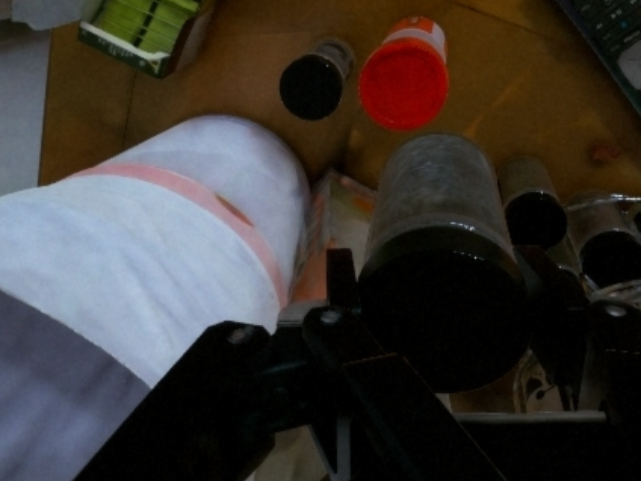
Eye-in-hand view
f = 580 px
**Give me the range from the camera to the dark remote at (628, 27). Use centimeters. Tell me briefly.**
Roughly 40.7 cm.

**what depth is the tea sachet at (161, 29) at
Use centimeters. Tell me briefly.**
Roughly 44.6 cm from the viewpoint.

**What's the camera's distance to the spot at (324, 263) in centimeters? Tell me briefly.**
Depth: 42.4 cm.

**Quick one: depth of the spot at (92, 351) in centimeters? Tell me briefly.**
46.0 cm, roughly.

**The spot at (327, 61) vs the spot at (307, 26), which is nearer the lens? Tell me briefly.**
Looks like the spot at (327, 61).

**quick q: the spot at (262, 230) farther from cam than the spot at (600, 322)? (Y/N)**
Y

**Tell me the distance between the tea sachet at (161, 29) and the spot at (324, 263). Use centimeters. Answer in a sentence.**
I get 22.0 cm.

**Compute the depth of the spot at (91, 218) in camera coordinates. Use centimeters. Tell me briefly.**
Looks like 25.8 cm.

